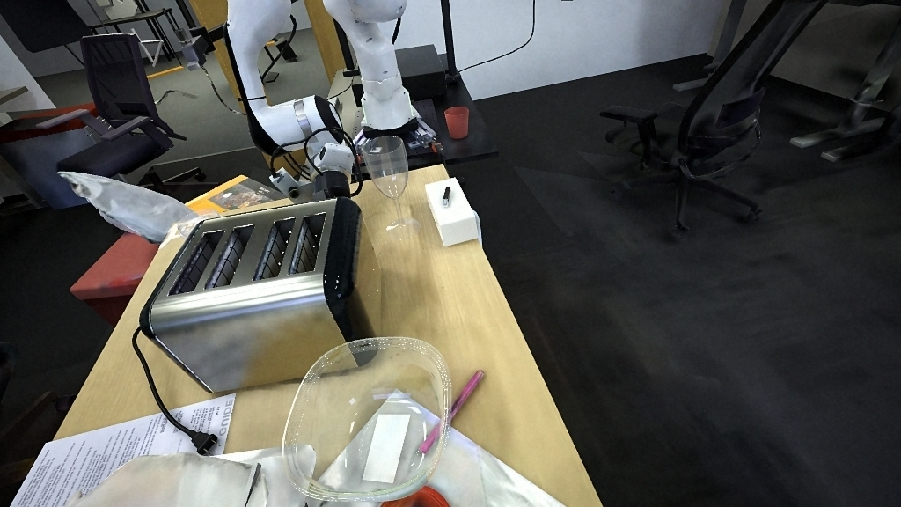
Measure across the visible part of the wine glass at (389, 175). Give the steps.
Physical span ≈ 21.8 cm
Edges: (380, 137), (405, 239)
Apparent span = √((405 − 380)² + (239 − 137)²) = 105 px
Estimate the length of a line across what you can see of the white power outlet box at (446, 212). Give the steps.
Physical span ≈ 8.1 cm
Edges: (433, 217), (469, 204)
Apparent span = √((469 − 433)² + (217 − 204)²) = 38 px
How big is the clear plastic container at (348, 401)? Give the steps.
Physical span ≈ 19.1 cm
Edges: (287, 419), (451, 419)
Apparent span = 451 − 287 = 164 px
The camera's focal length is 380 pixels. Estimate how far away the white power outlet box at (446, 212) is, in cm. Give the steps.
Depth = focal length × physical span ÷ apparent span = 380 × 8.1 ÷ 38 = 81.0 cm
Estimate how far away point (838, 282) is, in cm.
151.1
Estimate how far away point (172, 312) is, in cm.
49.2
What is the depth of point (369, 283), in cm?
61.6
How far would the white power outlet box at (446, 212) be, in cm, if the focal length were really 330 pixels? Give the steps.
Depth = focal length × physical span ÷ apparent span = 330 × 8.1 ÷ 38 = 70.3 cm
